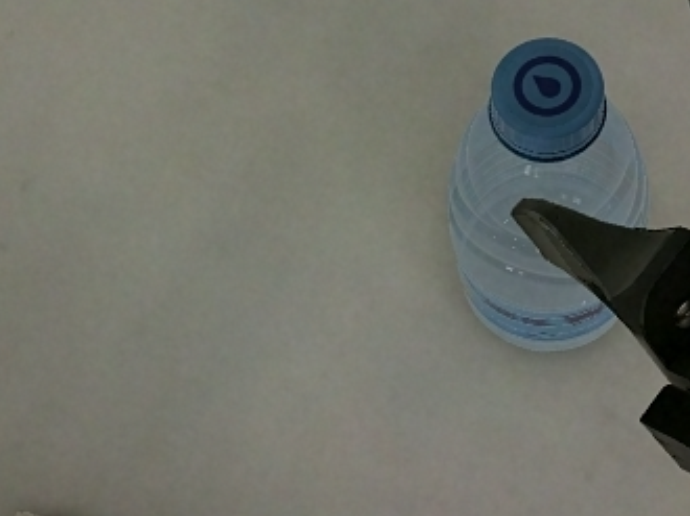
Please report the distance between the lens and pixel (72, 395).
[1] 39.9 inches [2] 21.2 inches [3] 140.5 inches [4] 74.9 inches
[2] 21.2 inches

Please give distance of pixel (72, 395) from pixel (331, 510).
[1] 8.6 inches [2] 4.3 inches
[2] 4.3 inches

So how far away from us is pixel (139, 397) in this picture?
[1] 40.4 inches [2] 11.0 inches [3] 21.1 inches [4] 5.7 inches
[3] 21.1 inches

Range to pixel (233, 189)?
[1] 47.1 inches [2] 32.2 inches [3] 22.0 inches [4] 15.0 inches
[3] 22.0 inches

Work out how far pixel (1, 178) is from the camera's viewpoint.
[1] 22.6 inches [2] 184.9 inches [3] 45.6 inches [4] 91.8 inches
[1] 22.6 inches

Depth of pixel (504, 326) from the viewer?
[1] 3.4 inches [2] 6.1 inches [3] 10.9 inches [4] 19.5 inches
[4] 19.5 inches

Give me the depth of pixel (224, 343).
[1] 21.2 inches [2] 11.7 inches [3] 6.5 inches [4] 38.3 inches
[1] 21.2 inches

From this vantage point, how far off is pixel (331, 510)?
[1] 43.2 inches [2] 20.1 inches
[2] 20.1 inches

